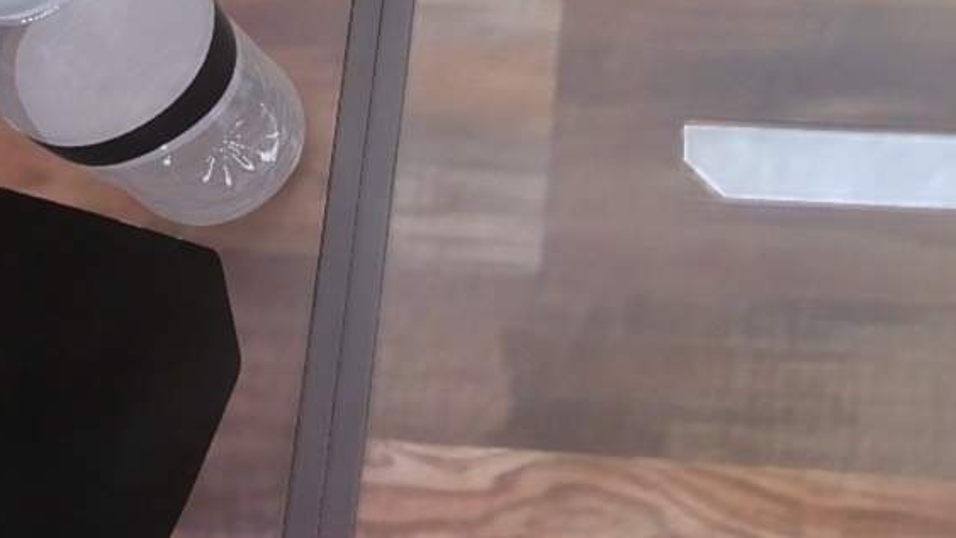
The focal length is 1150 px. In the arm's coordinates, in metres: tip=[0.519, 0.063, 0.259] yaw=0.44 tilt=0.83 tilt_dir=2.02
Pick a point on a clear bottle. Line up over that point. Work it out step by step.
Clear bottle: pixel (150, 65)
Going straight down, the gripper lands at: (646, 444)
Gap right in the picture ≈ -0.120 m
Gap up in the picture ≈ 0.083 m
Picture right, in the arm's axes = (cos(yaw), sin(yaw)) = (cos(0.44), sin(0.44)) = (0.905, 0.426)
Picture up, in the arm's axes = (-sin(yaw), cos(yaw)) = (-0.426, 0.905)
Move = gap right · picture right + gap up · picture up = -0.120 · (0.905, 0.426) + 0.083 · (-0.426, 0.905) = (-0.144, 0.024) m
Target = tip + move = (0.519, 0.063) + (-0.144, 0.024) = (0.375, 0.087) m
Length of the move = √((-0.144)² + 0.024²) = 0.146 m
Lined up before moving (within 0.02 m)? 0.146 ≥ 0.02, so no
